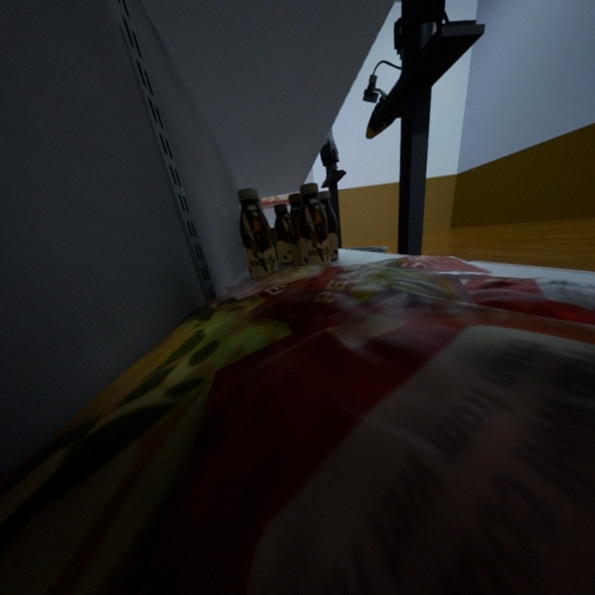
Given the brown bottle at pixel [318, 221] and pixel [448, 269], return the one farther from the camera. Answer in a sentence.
Between the brown bottle at pixel [318, 221] and pixel [448, 269], the one lying at greater depth is the brown bottle at pixel [318, 221].

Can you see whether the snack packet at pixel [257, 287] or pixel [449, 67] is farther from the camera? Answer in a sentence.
Of the two, the snack packet at pixel [257, 287] and pixel [449, 67], the farther is pixel [449, 67].

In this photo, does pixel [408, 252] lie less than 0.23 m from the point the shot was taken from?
No

